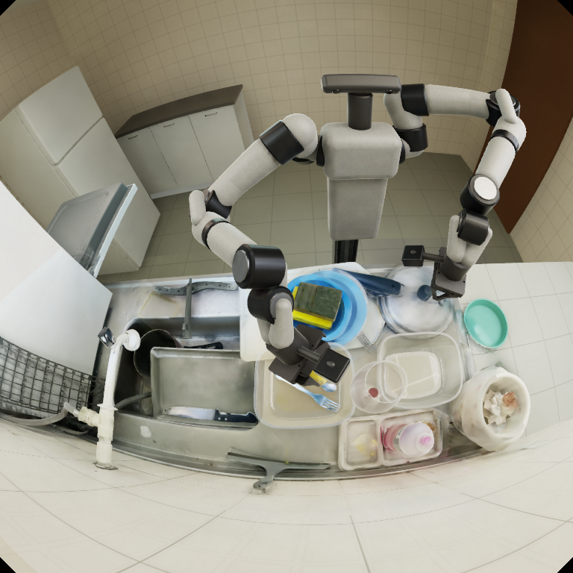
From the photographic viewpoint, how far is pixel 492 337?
2.061ft

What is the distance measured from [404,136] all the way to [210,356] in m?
0.821

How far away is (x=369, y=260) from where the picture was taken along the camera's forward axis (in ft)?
6.263

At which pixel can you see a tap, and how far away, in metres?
(104, 415), 0.381 metres

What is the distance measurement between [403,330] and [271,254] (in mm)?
475

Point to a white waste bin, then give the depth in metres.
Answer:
[464,403], 0.485 metres

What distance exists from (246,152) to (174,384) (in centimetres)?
69.0

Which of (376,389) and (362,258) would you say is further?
(362,258)

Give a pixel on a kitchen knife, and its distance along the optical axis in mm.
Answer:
(227,417), 740 mm

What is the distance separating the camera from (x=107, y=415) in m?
0.385

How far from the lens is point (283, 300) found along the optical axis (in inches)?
15.06

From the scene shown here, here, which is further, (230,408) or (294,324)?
(230,408)

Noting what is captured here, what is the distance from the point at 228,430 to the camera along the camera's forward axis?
0.619 meters

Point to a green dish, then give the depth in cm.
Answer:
(486, 327), 64.7 cm

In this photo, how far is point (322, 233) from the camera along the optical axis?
6.867 feet

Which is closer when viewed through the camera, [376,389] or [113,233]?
[376,389]

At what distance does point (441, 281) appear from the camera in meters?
0.465

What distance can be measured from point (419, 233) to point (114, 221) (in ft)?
6.758

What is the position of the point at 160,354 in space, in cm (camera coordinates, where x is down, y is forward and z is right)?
(21.5, 77.7, -39.7)

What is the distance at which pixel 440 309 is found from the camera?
0.669 metres

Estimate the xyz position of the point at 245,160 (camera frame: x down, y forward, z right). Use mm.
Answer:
(-267, 531, -86)
